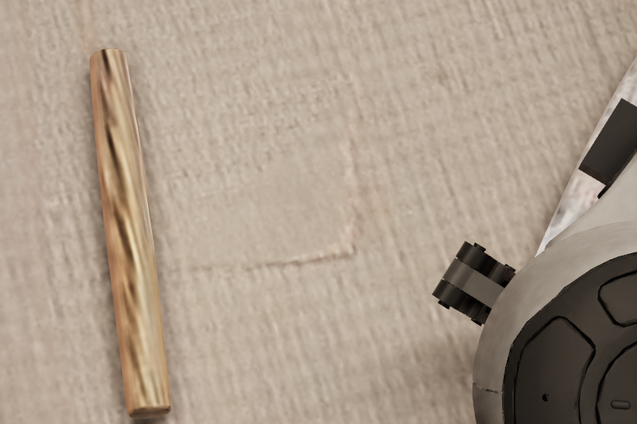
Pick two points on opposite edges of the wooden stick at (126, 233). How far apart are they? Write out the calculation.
Physical span ~ 2.0 cm
Endpoints: (105, 236), (151, 230)
Apparent span = sqrt((151 - 105)**2 + (236 - 230)**2) = 46 px
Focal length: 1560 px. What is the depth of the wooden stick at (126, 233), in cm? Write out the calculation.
Distance = focal length * physical span / apparent span = 1560 * 2.0 / 46 = 67.8 cm
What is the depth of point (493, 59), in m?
0.742
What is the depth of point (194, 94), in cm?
72.8
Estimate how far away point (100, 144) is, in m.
0.696
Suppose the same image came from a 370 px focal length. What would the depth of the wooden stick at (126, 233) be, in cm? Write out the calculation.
Distance = focal length * physical span / apparent span = 370 * 2.0 / 46 = 16.1 cm
